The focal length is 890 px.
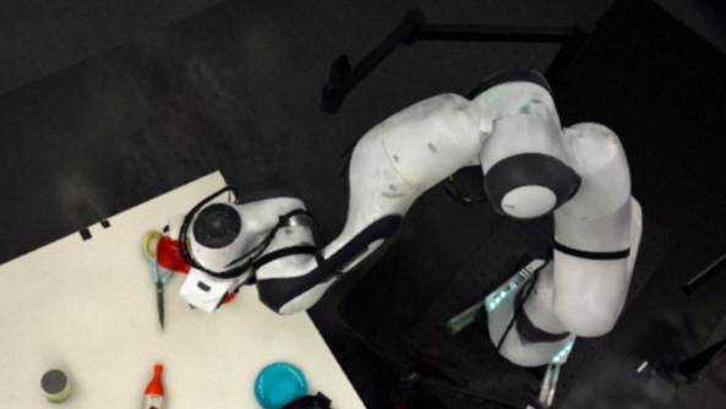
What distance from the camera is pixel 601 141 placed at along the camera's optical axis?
3.842ft

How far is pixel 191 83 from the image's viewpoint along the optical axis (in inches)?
111.39

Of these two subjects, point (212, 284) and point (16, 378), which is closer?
point (212, 284)

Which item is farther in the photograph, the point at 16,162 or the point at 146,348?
the point at 16,162

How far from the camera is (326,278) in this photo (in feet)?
4.119

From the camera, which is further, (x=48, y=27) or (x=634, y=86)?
(x=48, y=27)

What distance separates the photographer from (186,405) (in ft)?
5.252

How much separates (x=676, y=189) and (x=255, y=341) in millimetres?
993

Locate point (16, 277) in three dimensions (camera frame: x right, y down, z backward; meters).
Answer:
(-0.642, 0.135, -1.647)

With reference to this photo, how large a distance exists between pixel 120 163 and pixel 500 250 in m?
1.320

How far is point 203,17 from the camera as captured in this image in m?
2.959

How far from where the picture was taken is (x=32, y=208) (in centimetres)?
252.8

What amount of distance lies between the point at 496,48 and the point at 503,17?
149mm

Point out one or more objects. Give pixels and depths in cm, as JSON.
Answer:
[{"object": "scissors", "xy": [167, 277], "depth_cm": 169.4}, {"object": "green can", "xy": [59, 392], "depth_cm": 150.8}, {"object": "red ketchup bottle", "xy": [156, 401], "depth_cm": 156.1}]

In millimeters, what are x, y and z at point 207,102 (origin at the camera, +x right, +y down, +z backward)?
(-491, -323, -2809)

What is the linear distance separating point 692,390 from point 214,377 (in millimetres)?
1652

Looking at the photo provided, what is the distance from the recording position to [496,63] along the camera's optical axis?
122.85 inches

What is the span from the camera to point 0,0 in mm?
2831
